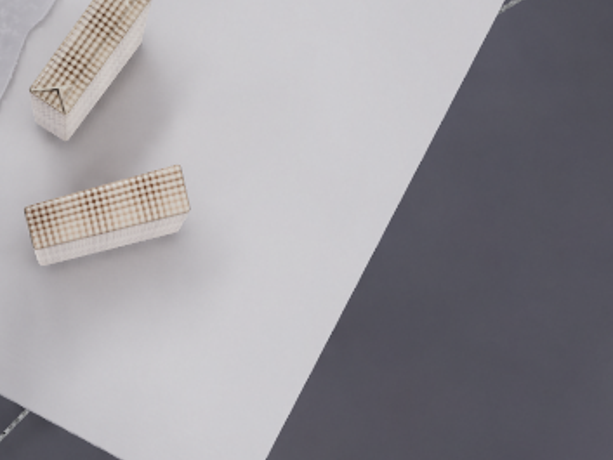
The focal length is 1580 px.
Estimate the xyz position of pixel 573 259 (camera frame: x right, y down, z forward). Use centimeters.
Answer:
(33.4, 3.7, 198.0)

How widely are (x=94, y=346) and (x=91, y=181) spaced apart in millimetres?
116

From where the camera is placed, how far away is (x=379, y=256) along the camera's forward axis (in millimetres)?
1946

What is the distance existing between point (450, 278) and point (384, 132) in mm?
828

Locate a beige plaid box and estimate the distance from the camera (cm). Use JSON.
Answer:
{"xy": [125, 9], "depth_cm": 102.0}

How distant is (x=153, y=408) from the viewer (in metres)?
1.090

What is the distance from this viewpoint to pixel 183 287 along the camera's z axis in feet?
3.629

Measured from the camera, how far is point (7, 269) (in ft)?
3.576

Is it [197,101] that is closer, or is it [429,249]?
[197,101]

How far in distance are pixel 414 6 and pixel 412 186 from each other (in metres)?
0.810

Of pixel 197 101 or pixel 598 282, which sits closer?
pixel 197 101

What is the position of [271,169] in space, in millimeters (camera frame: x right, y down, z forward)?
(-25, -43, 1129)

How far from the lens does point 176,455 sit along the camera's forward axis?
3.568ft

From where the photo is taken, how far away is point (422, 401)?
1.927 meters

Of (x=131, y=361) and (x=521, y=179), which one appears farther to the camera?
(x=521, y=179)

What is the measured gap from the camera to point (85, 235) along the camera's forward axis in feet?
3.281

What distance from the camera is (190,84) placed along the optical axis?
3.706ft

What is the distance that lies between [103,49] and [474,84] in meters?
1.042
